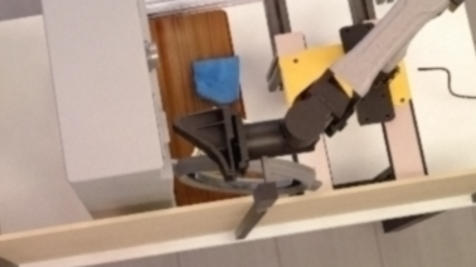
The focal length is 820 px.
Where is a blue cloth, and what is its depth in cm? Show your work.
Location: (226, 90)
Edge pixels: (215, 59), (221, 104)
Apparent span = sqrt((221 - 215)**2 + (104 - 59)**2) = 45 px
Real span ~ 9.7 cm
Distance = focal length * real span / apparent span = 820 * 9.7 / 45 = 176.8 cm
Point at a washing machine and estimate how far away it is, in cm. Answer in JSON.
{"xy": [102, 37], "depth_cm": 123.8}
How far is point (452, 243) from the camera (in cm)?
250.6
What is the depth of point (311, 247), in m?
2.525
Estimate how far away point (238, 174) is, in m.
1.231
